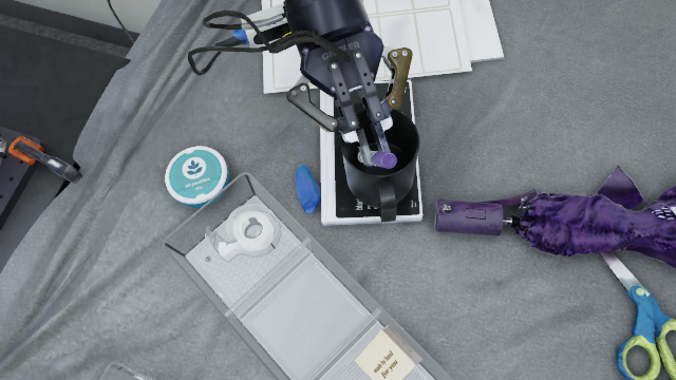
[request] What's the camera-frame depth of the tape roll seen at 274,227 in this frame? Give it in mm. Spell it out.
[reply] Six hundred fifty millimetres
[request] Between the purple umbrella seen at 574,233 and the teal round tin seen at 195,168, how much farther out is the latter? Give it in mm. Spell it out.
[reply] Ninety-five millimetres
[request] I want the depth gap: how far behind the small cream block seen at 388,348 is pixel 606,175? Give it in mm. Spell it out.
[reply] One hundred millimetres
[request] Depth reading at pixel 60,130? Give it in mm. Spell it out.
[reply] Seven hundred forty-eight millimetres
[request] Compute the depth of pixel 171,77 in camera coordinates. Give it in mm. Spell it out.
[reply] Seven hundred sixty-eight millimetres
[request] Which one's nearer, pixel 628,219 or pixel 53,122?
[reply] Pixel 628,219
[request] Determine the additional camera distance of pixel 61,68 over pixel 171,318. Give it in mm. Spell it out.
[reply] One hundred fifty-one millimetres
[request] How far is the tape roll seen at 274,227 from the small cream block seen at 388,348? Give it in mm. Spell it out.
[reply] One hundred ninety-two millimetres
